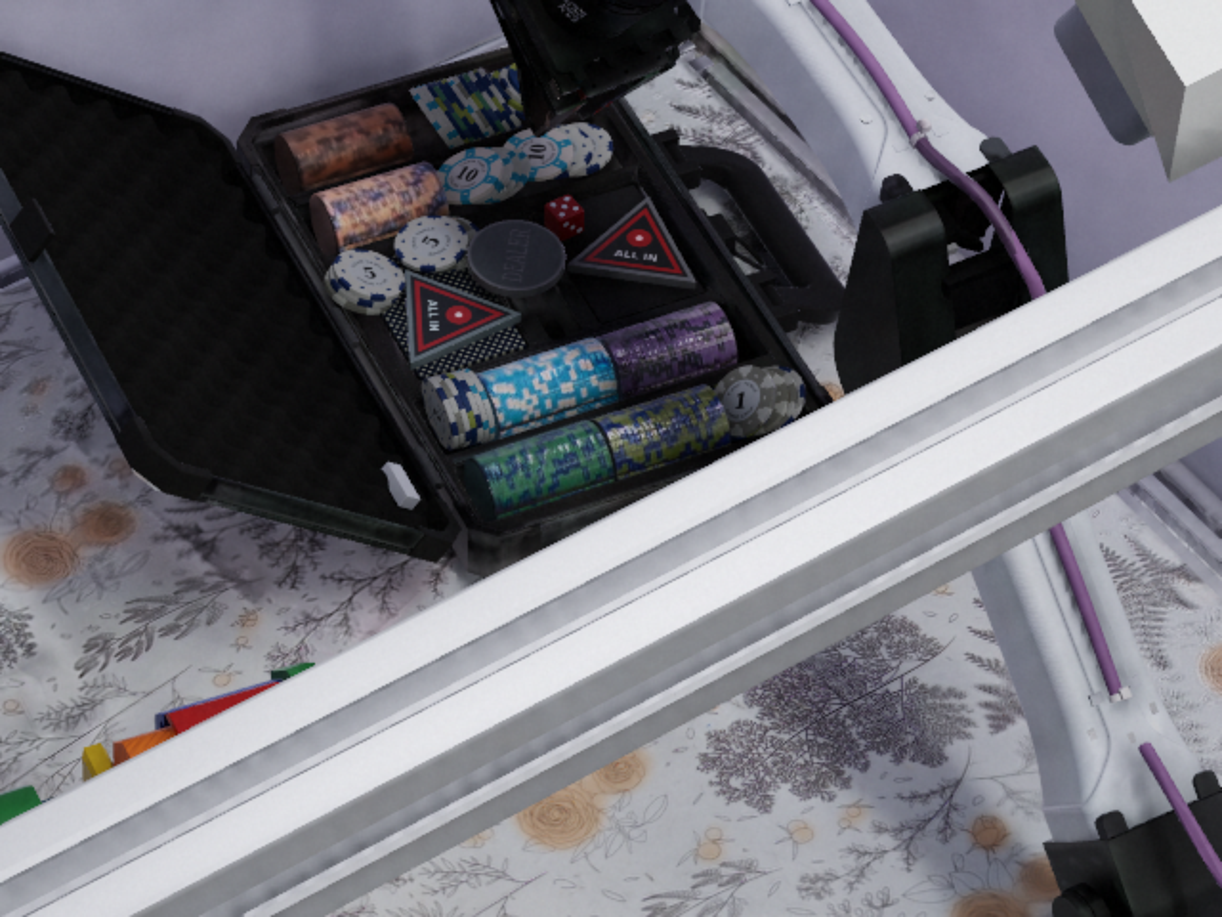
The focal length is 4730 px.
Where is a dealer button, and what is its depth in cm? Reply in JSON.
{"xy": [527, 256], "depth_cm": 254.1}
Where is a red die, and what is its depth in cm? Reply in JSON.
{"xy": [556, 214], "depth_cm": 256.2}
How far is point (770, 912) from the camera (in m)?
2.318
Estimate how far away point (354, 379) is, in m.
2.485
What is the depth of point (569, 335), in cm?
252.5
